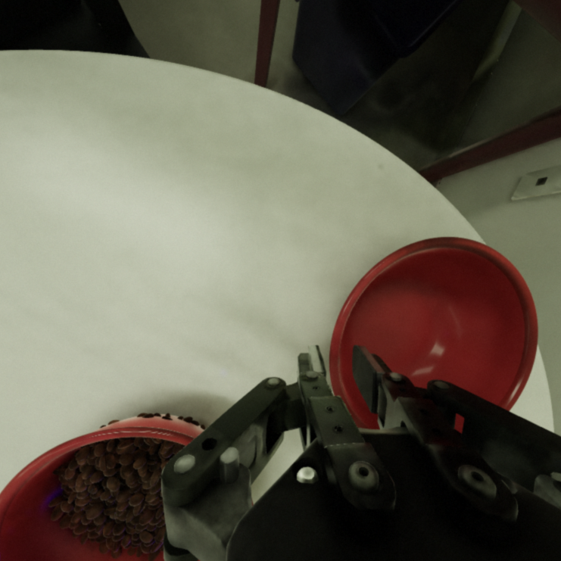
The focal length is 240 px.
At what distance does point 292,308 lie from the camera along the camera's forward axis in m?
0.217

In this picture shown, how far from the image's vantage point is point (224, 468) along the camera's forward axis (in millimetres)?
69

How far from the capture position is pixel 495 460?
85 millimetres

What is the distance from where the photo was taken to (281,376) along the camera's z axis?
224 mm

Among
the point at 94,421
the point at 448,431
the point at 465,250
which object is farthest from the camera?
the point at 94,421

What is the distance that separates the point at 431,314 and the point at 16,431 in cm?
36.5

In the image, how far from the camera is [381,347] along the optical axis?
0.754 feet

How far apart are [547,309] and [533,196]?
288 millimetres

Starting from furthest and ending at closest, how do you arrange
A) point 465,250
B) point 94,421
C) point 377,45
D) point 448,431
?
1. point 377,45
2. point 94,421
3. point 465,250
4. point 448,431

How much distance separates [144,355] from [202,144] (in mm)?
175

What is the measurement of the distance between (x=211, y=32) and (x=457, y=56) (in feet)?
3.162

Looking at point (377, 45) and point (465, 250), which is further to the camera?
point (377, 45)

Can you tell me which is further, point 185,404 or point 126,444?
point 185,404

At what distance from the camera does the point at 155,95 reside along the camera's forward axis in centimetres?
17.8

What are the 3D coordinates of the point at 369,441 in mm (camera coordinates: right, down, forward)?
(29, 52, 79)

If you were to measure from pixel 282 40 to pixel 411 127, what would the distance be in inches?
23.18

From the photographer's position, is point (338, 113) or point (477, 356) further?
point (338, 113)

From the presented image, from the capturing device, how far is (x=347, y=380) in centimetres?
20.3

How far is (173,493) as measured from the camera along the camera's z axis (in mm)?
61

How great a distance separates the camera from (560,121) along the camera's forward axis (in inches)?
21.52

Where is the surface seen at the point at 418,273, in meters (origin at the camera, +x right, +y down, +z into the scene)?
(0.123, -0.006, 0.217)

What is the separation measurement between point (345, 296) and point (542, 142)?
2.607 ft

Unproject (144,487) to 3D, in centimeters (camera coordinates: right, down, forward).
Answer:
(-10.0, 15.3, 18.2)
